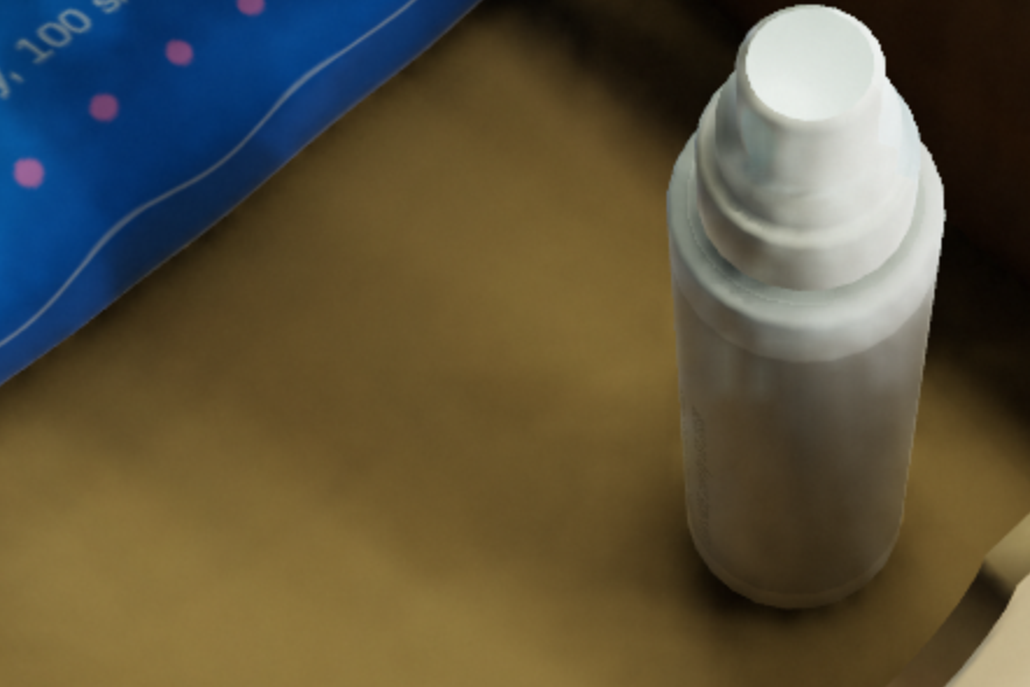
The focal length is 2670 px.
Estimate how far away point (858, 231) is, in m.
0.248
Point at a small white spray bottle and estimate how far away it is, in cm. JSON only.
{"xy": [805, 322], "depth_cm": 25.6}
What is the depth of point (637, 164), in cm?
36.4
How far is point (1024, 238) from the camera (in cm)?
34.3
